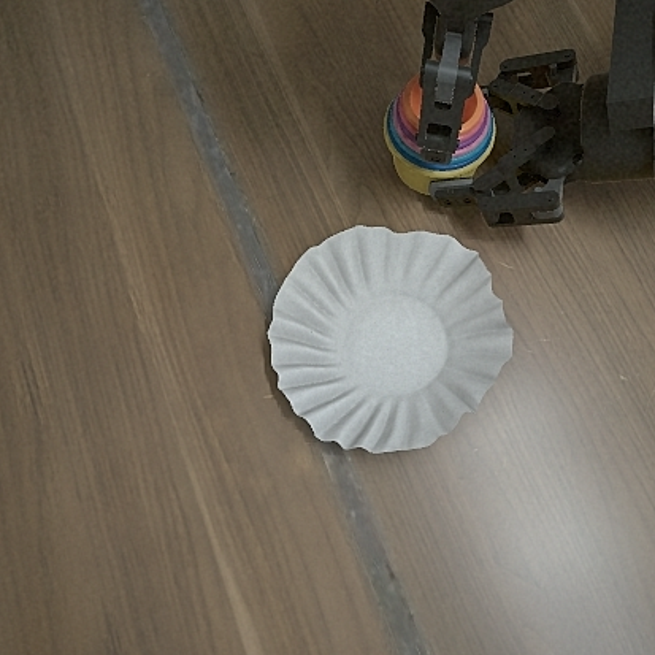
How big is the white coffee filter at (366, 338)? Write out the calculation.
True size ≈ 17.4 cm
Edges: (269, 328), (512, 354)
Size in the image = √((512 − 269)² + (354 − 328)²) = 244 px
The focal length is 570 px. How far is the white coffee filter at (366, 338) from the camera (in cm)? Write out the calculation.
Depth = focal length × true size / size in the image = 570 × 17.4 / 244 = 40.6 cm
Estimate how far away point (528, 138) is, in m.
0.42
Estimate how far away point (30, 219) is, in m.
0.45
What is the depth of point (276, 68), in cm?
50.0
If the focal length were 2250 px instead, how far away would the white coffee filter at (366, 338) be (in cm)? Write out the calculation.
Depth = focal length × true size / size in the image = 2250 × 17.4 / 244 = 160.5 cm
